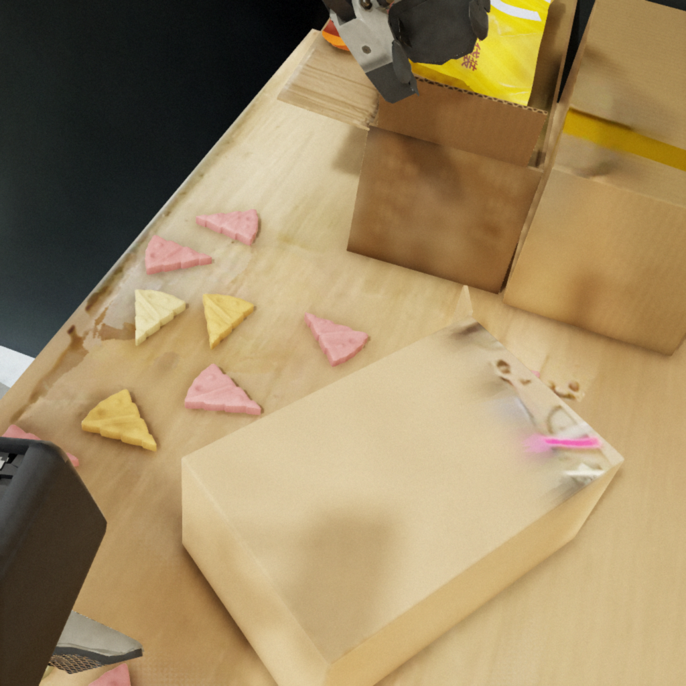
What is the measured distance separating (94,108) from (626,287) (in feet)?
2.535

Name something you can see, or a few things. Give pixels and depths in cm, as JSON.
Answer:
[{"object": "brown cardboard box", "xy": [349, 592], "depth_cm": 39.7}]

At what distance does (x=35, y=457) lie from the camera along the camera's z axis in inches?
5.63

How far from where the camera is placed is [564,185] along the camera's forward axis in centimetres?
58.7

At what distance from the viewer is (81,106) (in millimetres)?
1124

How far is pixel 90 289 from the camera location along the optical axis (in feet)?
4.457

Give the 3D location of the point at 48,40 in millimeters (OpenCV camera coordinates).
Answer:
(-370, -380, 1073)

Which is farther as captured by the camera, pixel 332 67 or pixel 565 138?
pixel 332 67

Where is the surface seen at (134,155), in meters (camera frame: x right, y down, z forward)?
(-0.280, -0.252, 1.149)

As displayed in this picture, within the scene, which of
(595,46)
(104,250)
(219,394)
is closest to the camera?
(219,394)

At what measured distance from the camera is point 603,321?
0.656m

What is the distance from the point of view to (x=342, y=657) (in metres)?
0.378

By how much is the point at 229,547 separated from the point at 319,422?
82 millimetres

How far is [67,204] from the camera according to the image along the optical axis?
125.2cm

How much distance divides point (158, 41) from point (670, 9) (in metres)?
0.575

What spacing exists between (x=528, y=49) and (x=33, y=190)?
0.850 m

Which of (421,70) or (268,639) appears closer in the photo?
(268,639)

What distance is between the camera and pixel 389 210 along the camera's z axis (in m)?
0.653
